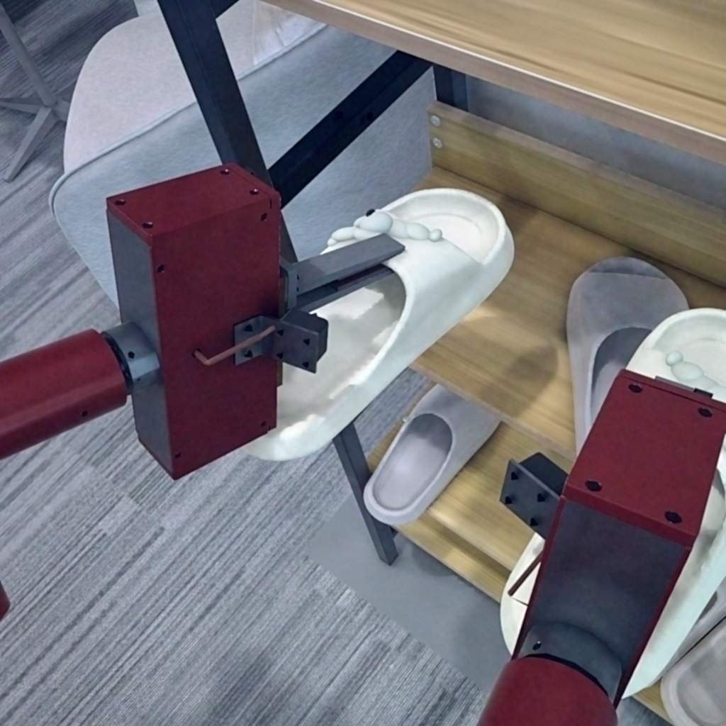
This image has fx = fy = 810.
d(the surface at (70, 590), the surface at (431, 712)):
669 millimeters
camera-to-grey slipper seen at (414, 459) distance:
1118 millimeters
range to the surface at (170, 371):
419 millimeters
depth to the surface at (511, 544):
1054 millimeters
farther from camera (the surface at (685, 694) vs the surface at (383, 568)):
the surface at (383, 568)
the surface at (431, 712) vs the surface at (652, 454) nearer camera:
the surface at (652, 454)
